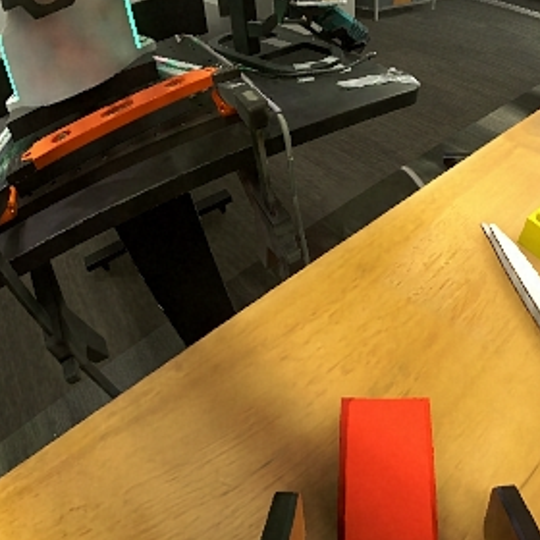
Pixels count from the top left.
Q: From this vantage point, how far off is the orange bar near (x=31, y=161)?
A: I'd estimate 282 millimeters.
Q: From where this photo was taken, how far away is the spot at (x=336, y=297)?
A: About 185 millimeters from the camera.
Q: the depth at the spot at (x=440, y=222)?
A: It's about 205 millimeters away.
